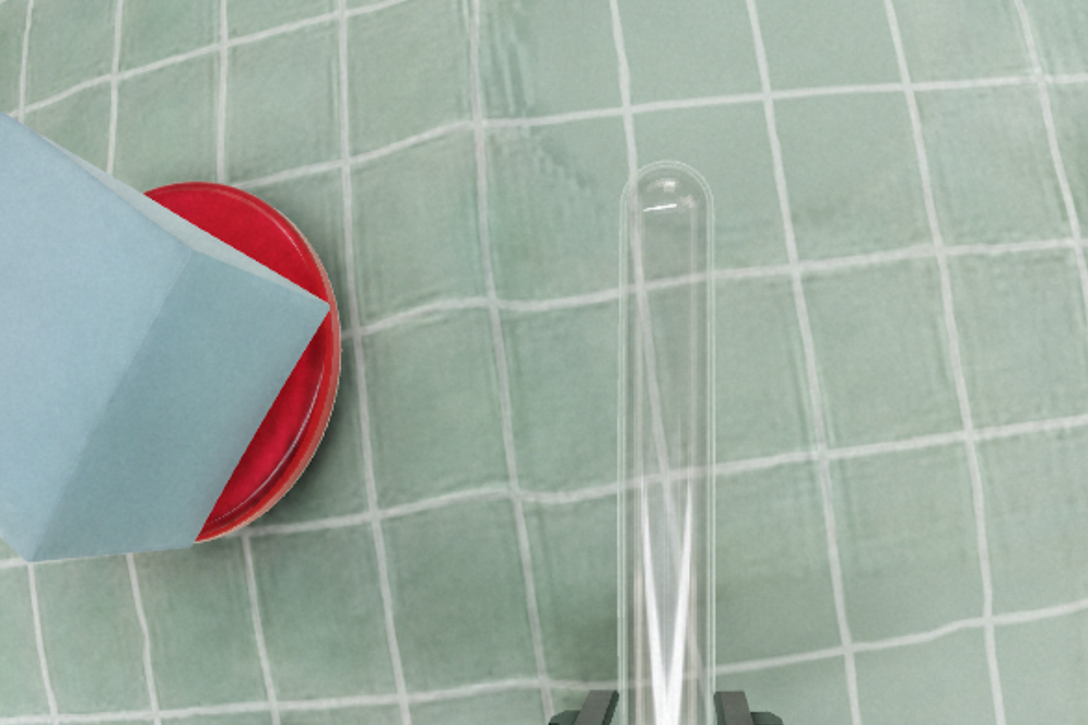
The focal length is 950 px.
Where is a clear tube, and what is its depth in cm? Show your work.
Position in the image: (660, 538)
Endpoints: (617, 468), (714, 468)
Apparent span = 714 - 617 = 97 px
Real span ~ 2.0 cm
Distance from the camera = focal length * real span / apparent span = 950 * 2.0 / 97 = 19.6 cm
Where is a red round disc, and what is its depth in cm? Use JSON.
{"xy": [316, 373], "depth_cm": 22.3}
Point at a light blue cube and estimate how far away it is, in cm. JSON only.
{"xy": [73, 279], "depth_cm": 15.5}
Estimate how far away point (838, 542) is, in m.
0.234
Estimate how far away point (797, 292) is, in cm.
23.5
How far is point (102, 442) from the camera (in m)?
0.160
